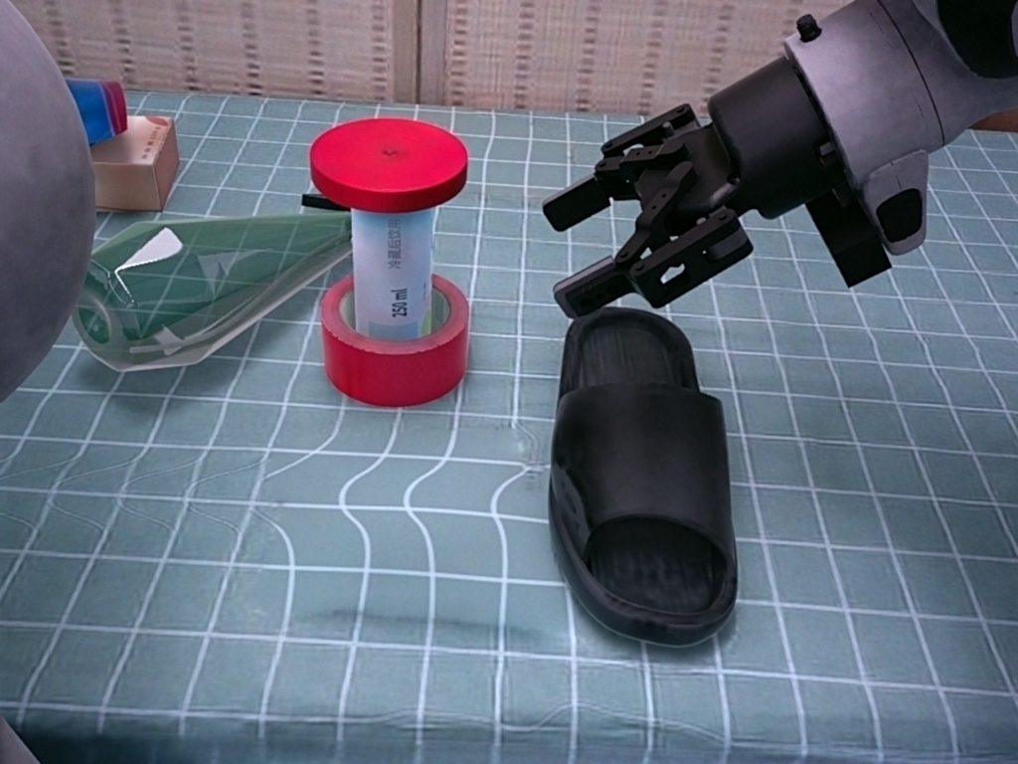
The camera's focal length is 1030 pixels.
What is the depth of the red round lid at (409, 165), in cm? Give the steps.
True size ≈ 9.4 cm
Opposite edges: (310, 165), (468, 165)
Apparent size = 468 - 310 = 158 px
Distance from the camera = focal length * true size / apparent size = 1030 * 9.4 / 158 = 61.3 cm
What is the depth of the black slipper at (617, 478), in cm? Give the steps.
True size ≈ 10.4 cm
Opposite edges: (548, 485), (729, 469)
Apparent size = sqrt((729 - 548)^2 + (485 - 469)^2) = 182 px
Distance from the camera = focal length * true size / apparent size = 1030 * 10.4 / 182 = 58.9 cm
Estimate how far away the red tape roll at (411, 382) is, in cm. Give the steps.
True size ≈ 9.8 cm
Opposite edges: (322, 341), (468, 340)
Apparent size = sqrt((468 - 322)^2 + (341 - 340)^2) = 146 px
Distance from the camera = focal length * true size / apparent size = 1030 * 9.8 / 146 = 69.1 cm
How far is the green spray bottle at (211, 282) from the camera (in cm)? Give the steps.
True size ≈ 9.0 cm
Opposite edges: (208, 217), (215, 350)
Apparent size = sqrt((215 - 208)^2 + (350 - 217)^2) = 133 px
Distance from the camera = focal length * true size / apparent size = 1030 * 9.0 / 133 = 69.7 cm
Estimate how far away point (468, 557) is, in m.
0.598
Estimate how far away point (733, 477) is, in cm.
66.3
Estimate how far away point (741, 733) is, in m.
0.520
